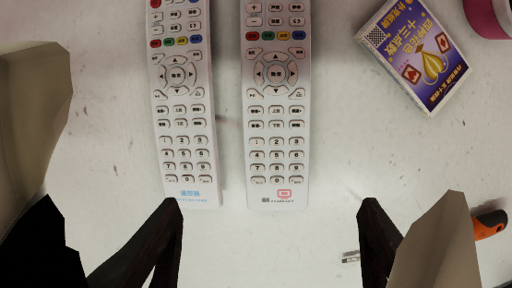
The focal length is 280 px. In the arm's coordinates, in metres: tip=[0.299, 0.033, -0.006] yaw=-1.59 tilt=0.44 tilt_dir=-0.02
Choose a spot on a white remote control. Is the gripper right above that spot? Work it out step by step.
White remote control: pixel (185, 52)
Where the gripper would land: (273, 139)
Offset right in the image ~ -0.063 m
Offset up in the image ~ 0.064 m
Image right, in the arm's axes = (cos(yaw), sin(yaw)) = (cos(-1.59), sin(-1.59)) = (-0.019, -1.000)
Image up, in the arm's axes = (-sin(yaw), cos(yaw)) = (1.000, -0.019)
Move = offset right * image right + offset up * image up = -0.063 * (-0.019, -1.000) + 0.064 * (1.000, -0.019) = (0.065, 0.062) m
Target = tip + move = (0.299, 0.033) + (0.065, 0.062) = (0.364, 0.095) m
Distance to move = sqrt(0.065**2 + 0.062**2) = 0.090 m
Lined up (within 0.02 m)? 0.090 >= 0.02, so no
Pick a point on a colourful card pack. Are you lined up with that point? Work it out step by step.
Colourful card pack: pixel (389, 39)
Where the gripper would land: (273, 139)
Offset right in the image ~ 0.084 m
Offset up in the image ~ 0.075 m
Image right, in the arm's axes = (cos(yaw), sin(yaw)) = (cos(-1.59), sin(-1.59)) = (-0.019, -1.000)
Image up, in the arm's axes = (-sin(yaw), cos(yaw)) = (1.000, -0.019)
Move = offset right * image right + offset up * image up = 0.084 * (-0.019, -1.000) + 0.075 * (1.000, -0.019) = (0.073, -0.085) m
Target = tip + move = (0.299, 0.033) + (0.073, -0.085) = (0.372, -0.052) m
Distance to move = sqrt(0.073**2 + (-0.085)**2) = 0.112 m
Lined up (within 0.02 m)? 0.112 >= 0.02, so no
